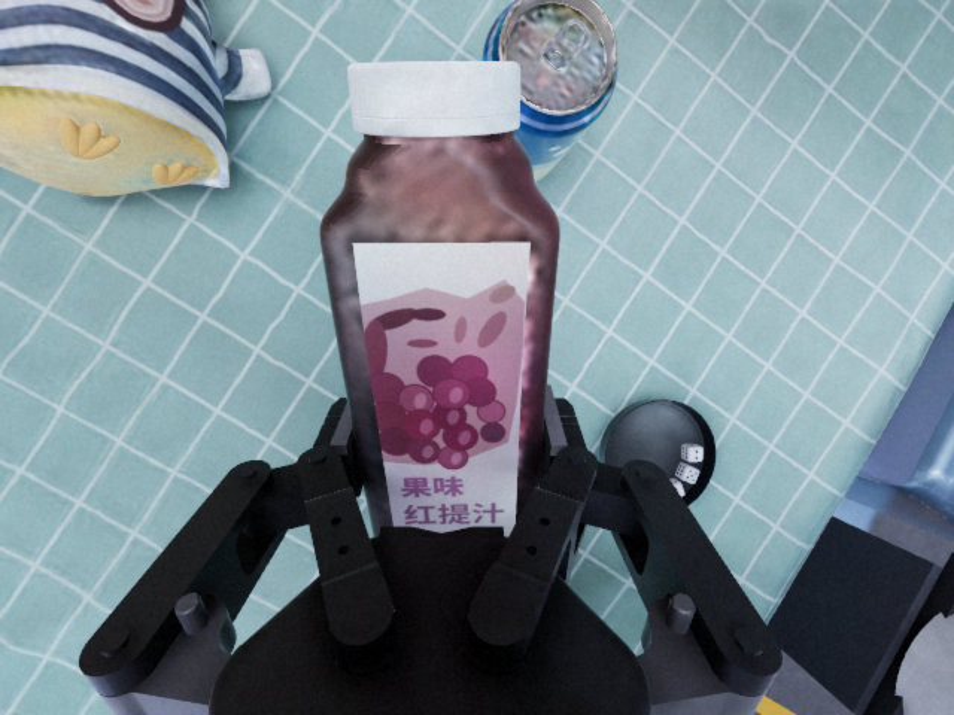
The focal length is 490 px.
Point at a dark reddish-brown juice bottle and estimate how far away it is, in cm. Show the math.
Location: (431, 303)
Edges: (335, 335), (551, 333)
Apparent size = sqrt((551 - 335)**2 + (335 - 333)**2) = 216 px
Real size ~ 5.8 cm
Depth = focal length * real size / apparent size = 490 * 5.8 / 216 = 13.2 cm
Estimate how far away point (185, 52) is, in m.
0.226
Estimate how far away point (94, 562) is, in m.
0.311
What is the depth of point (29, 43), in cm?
19.2
